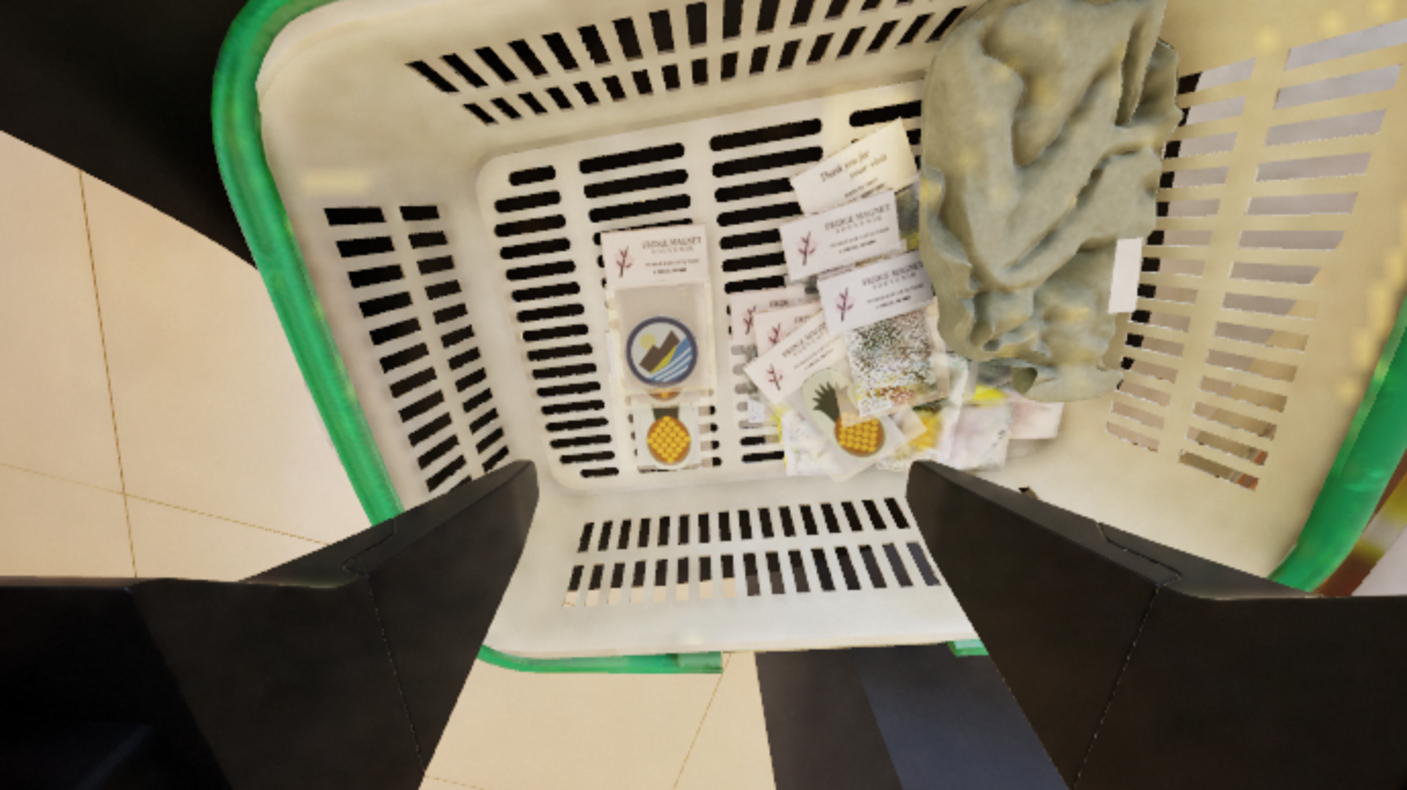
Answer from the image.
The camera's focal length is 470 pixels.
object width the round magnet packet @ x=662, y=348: 63 millimetres.
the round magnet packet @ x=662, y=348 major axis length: 97 millimetres.
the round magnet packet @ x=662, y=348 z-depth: 284 millimetres.
